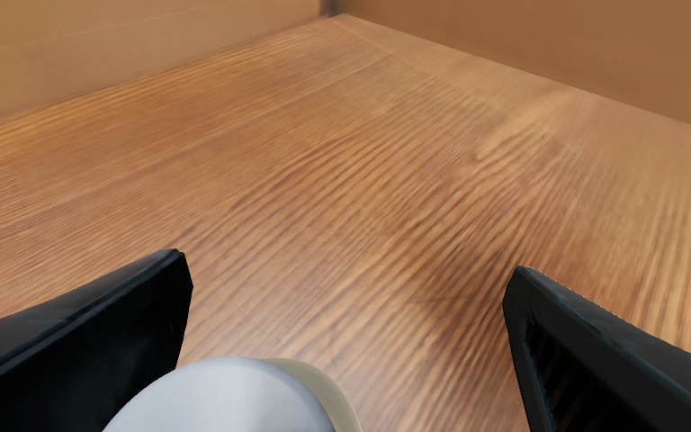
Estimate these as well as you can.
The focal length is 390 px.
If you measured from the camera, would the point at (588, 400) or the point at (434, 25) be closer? the point at (588, 400)
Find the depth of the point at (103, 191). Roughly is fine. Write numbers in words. thirty-one centimetres
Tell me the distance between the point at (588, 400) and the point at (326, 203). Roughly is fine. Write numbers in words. twenty-six centimetres
